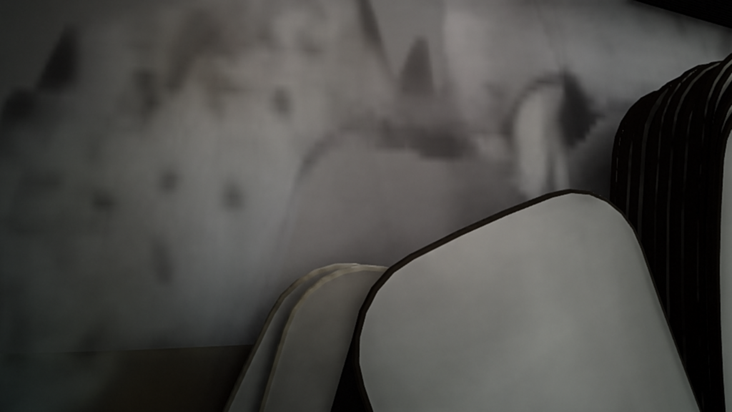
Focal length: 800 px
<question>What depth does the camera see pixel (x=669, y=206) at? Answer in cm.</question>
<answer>Around 21.2 centimetres</answer>
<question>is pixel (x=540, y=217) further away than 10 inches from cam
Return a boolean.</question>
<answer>False</answer>
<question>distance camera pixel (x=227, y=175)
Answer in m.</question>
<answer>Around 0.203 metres</answer>
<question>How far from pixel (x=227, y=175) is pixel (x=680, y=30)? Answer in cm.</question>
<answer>Around 16.5 centimetres</answer>
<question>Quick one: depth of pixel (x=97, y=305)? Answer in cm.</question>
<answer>Around 18.6 centimetres</answer>
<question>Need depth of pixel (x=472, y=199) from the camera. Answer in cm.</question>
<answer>Around 22.8 centimetres</answer>
